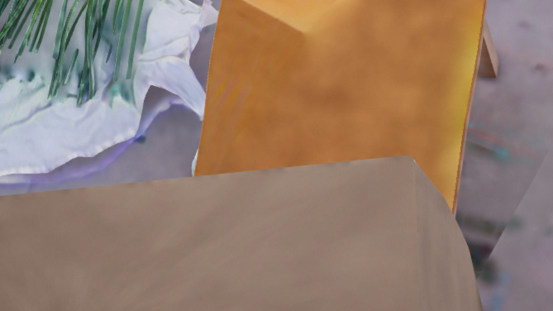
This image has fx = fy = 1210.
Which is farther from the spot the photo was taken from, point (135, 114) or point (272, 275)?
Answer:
point (135, 114)
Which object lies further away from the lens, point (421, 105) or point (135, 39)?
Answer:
point (135, 39)
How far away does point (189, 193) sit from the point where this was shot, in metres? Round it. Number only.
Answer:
1.6
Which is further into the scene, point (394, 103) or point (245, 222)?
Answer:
point (394, 103)
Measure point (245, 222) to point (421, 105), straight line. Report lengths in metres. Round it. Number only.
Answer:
0.6
